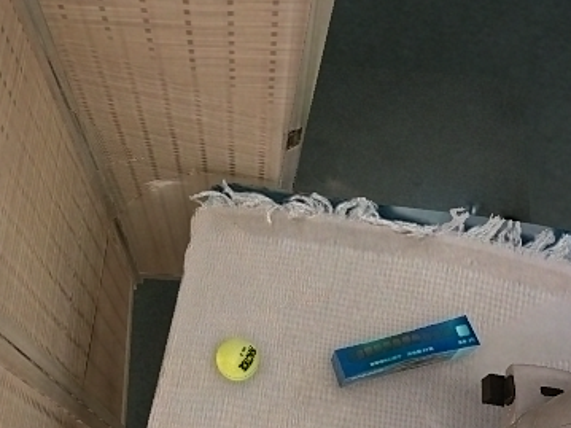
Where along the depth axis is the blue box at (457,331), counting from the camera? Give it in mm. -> approx. 886 millimetres
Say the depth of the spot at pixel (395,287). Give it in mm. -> approx. 981 millimetres
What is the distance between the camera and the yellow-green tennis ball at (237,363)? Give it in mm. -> approx. 831 millimetres
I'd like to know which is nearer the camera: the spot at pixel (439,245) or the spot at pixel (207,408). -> the spot at pixel (207,408)
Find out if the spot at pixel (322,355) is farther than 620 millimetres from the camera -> yes
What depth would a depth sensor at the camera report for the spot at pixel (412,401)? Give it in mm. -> approx. 883 millimetres
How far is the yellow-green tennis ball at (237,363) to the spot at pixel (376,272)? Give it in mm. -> approx. 300 millimetres
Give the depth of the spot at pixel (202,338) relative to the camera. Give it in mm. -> approx. 911 millimetres
